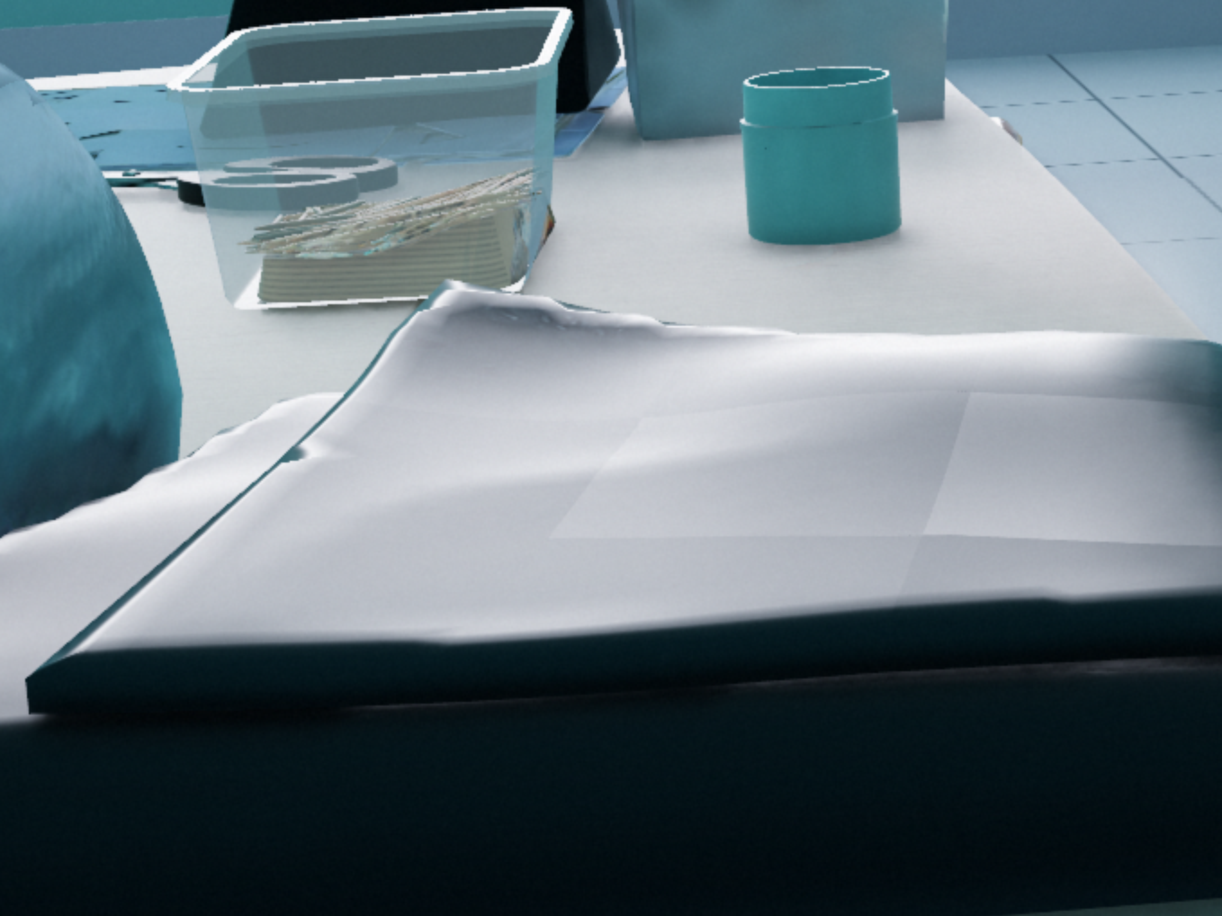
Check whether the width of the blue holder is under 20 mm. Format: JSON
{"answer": false}

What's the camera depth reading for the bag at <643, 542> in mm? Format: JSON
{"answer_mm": 576}

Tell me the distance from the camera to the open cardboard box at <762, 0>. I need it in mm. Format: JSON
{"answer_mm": 1296}

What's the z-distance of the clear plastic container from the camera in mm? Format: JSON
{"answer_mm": 995}

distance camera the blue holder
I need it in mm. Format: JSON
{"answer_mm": 1049}

